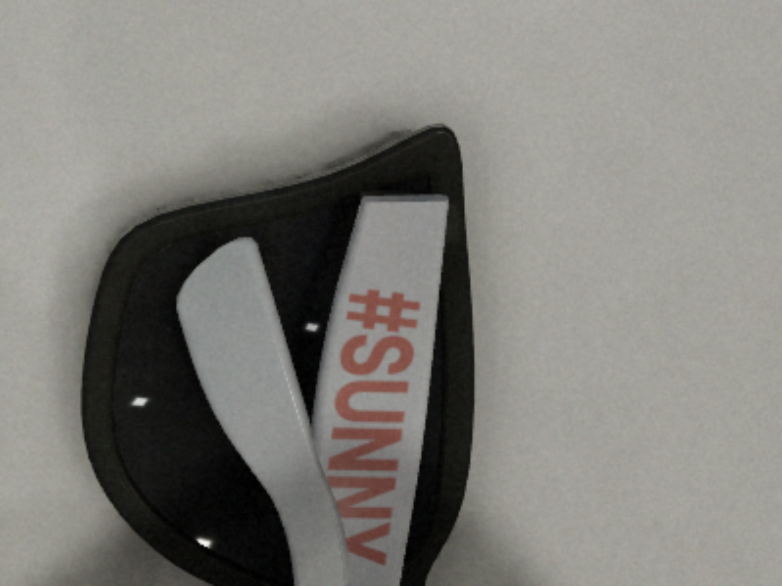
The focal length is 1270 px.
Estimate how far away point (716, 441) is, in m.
0.17
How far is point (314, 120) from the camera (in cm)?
15.7
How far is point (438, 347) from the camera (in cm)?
15.9
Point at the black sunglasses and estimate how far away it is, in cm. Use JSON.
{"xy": [338, 332], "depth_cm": 14.1}
